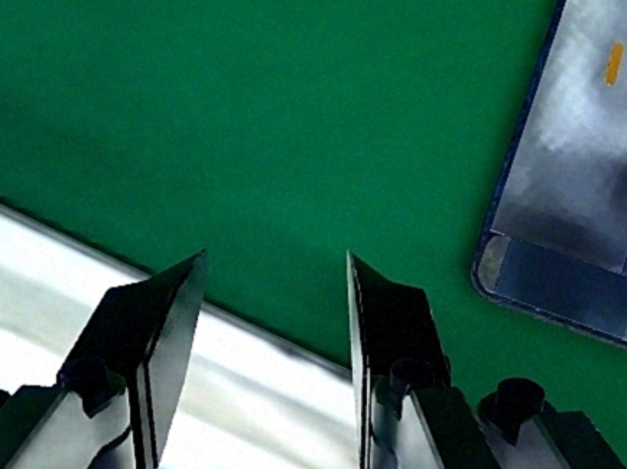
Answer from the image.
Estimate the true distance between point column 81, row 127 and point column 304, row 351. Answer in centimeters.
8.9 cm

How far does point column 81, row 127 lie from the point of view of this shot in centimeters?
20.9 cm

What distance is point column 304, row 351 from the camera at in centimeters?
19.3 cm

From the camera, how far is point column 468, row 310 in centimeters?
20.1 cm

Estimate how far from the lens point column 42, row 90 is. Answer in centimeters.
21.0 cm

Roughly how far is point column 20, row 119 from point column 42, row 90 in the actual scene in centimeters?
1.0 cm

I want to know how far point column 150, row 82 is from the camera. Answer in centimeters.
21.0 cm

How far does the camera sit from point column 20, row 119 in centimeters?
20.9 cm

